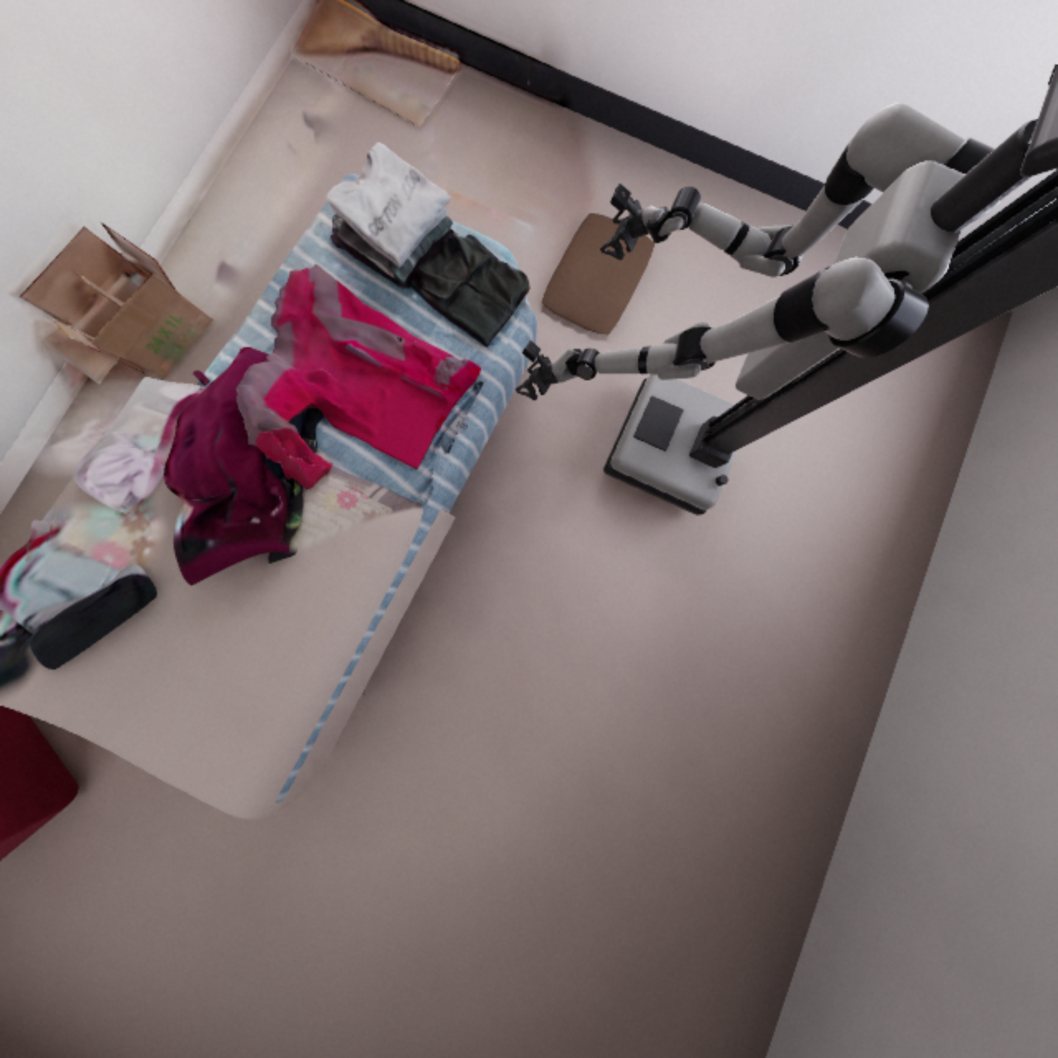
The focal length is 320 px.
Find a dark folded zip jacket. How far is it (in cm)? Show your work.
Pixel: (491, 300)
Edges: (433, 257), (511, 315)
Apparent size = √((511 − 433)² + (315 − 257)²) = 97 px
Physical size ≈ 34.6 cm
Depth = focal length × physical size / apparent size = 320 × 34.6 / 97 = 114.1 cm
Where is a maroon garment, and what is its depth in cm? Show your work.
Pixel: (207, 529)
Edges: (163, 476), (265, 457)
Apparent size = √((265 − 163)² + (476 − 457)²) = 104 px
Physical size ≈ 29.2 cm
Depth = focal length × physical size / apparent size = 320 × 29.2 / 104 = 89.8 cm
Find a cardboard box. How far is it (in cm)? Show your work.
Pixel: (159, 323)
Edges: (69, 361), (158, 264)
Apparent size = √((158 − 69)² + (361 − 264)²) = 132 px
Physical size ≈ 56.7 cm
Depth = focal length × physical size / apparent size = 320 × 56.7 / 132 = 137.5 cm
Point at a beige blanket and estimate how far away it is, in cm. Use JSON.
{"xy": [240, 731], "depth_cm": 94.2}
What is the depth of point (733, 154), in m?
1.609
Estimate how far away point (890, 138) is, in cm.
54.2
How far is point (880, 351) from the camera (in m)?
0.528
